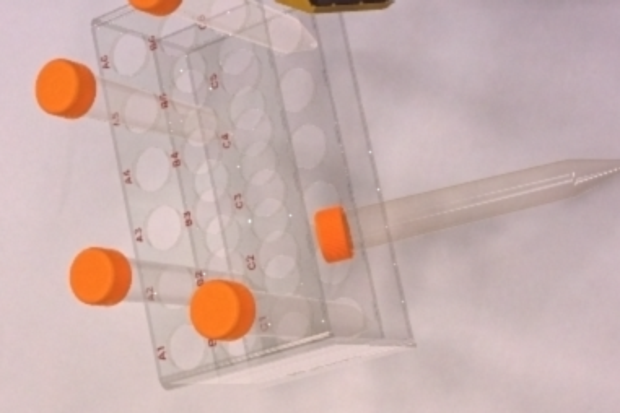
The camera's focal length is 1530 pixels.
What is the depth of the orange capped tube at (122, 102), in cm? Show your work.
Physical size ≈ 1.5 cm
Opposite edges: (118, 123), (127, 84)
Size in the image = √((127 - 118)² + (123 - 84)²) = 40 px
Distance = focal length · physical size / size in the image = 1530 · 1.5 / 40 = 57.4 cm
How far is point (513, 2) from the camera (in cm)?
60.2
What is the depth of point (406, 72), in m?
0.625
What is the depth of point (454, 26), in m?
0.614
